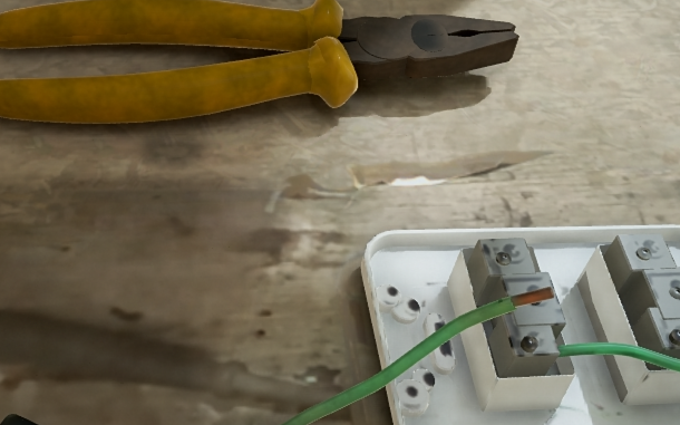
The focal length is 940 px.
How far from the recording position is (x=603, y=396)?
11.58 inches

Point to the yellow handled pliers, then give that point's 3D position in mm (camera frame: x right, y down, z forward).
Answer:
(352,47), at (4, -61, 355)

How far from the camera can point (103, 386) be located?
276 millimetres

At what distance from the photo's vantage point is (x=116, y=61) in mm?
360

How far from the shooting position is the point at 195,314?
0.972 ft

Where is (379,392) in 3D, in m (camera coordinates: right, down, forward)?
(0.012, 0.055, 0.289)

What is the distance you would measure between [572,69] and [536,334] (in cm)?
15.5

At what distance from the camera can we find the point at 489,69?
38.5 cm

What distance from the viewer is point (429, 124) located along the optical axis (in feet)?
1.188

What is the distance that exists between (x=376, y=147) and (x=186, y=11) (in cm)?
8.8

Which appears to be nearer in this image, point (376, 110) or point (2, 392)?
point (2, 392)

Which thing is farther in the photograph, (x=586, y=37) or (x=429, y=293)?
(x=586, y=37)

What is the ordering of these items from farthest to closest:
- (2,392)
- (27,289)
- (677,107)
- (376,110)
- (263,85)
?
(677,107) > (376,110) > (263,85) > (27,289) > (2,392)

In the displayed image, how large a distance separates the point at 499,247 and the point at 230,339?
0.286 ft

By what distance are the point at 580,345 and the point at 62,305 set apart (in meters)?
0.156

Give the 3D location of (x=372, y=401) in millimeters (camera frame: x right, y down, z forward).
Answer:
(10, 57, 287)

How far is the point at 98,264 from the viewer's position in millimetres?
302

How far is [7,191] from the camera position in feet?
1.033
